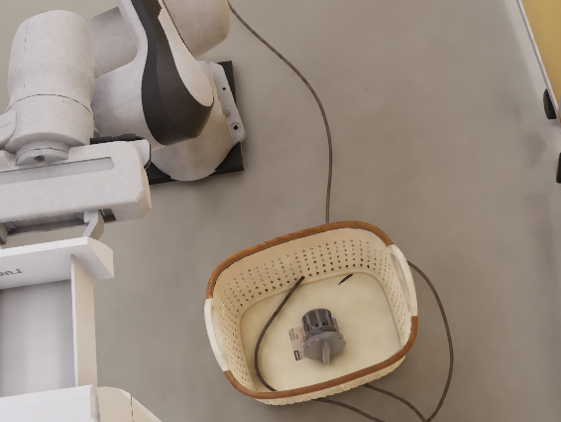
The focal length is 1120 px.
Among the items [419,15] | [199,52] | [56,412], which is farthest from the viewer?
[419,15]

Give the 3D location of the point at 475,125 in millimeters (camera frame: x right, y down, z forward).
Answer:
(323, -142, 1863)

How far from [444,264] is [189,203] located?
0.433 metres

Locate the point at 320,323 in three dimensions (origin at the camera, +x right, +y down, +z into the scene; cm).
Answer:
(6.1, 17.0, 170.1)

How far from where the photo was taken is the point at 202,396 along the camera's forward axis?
1.740 meters

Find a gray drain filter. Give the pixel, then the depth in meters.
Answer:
(312, 349), 1.693 meters

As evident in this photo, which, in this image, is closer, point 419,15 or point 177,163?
point 177,163

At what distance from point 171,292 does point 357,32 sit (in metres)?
0.560

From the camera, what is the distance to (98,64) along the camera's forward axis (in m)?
1.540

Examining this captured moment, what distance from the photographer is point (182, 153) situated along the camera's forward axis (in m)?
1.806

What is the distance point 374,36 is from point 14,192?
3.323 ft

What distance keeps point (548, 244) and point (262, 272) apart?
45.5cm

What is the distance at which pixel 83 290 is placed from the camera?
97.0cm

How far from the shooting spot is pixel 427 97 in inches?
74.59

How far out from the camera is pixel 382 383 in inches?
67.45

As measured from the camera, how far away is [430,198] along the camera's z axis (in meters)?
1.823

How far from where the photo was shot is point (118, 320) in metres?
1.807

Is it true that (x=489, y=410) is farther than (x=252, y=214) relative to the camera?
No
